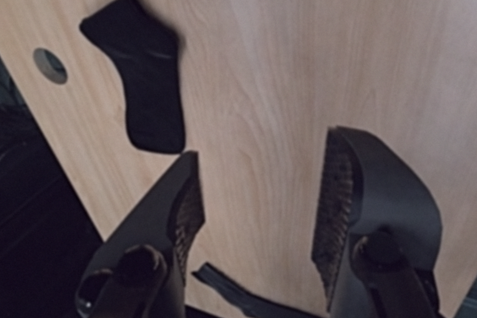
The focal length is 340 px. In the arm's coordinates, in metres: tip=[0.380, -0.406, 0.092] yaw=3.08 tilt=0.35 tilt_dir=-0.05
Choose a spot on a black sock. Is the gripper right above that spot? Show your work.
Black sock: pixel (151, 97)
Spot straight below the gripper: (342, 7)
Error right in the image ≈ -0.195 m
Error up in the image ≈ -0.121 m
Image right, in the arm's axes = (cos(yaw), sin(yaw)) = (cos(3.08), sin(3.08)) = (-0.998, 0.062)
Image up, in the arm's axes = (-sin(yaw), cos(yaw)) = (-0.062, -0.998)
Move = error right * image right + error up * image up = -0.195 * (-0.998, 0.062) + (-0.121) * (-0.062, -0.998) = (0.202, 0.109) m
New position = tip + move = (0.380, -0.406) + (0.202, 0.109) = (0.582, -0.297) m
Length of the move = sqrt(0.202^2 + 0.109^2) = 0.230 m
Lined up (within 0.02 m)? 0.230 >= 0.02, so no
